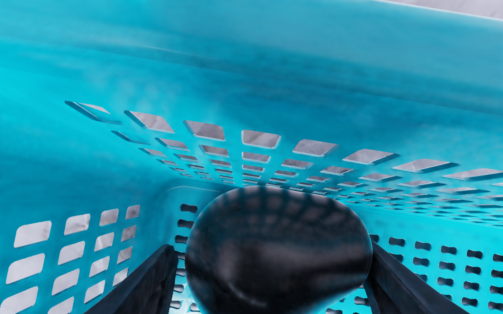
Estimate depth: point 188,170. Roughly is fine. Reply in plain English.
Maybe 9 centimetres.
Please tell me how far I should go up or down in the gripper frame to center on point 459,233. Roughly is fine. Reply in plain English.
Go 1 centimetre down.
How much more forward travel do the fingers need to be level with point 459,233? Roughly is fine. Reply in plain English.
2 centimetres from the fingertips.
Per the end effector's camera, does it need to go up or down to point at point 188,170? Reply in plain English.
Needs to go up.
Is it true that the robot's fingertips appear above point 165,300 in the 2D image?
Yes.
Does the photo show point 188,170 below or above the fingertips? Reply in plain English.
Point 188,170 appears above the fingertips in the photo.
